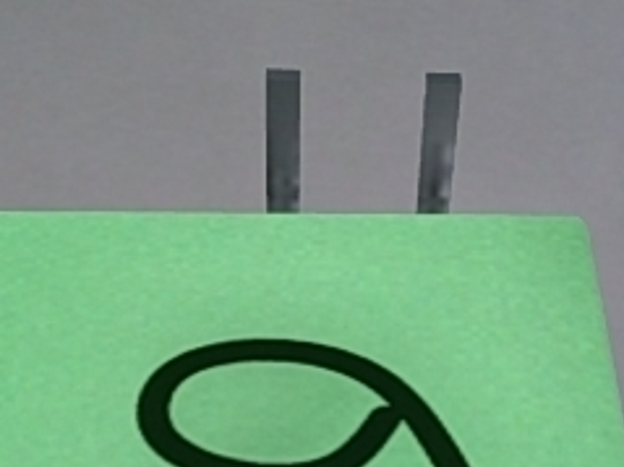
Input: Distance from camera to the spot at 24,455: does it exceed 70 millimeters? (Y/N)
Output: Y
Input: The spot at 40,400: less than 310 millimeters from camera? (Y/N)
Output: Y
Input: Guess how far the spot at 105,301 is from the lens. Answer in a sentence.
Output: That's 149 millimeters.
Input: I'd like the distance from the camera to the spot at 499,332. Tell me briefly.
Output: 146 millimeters, roughly.
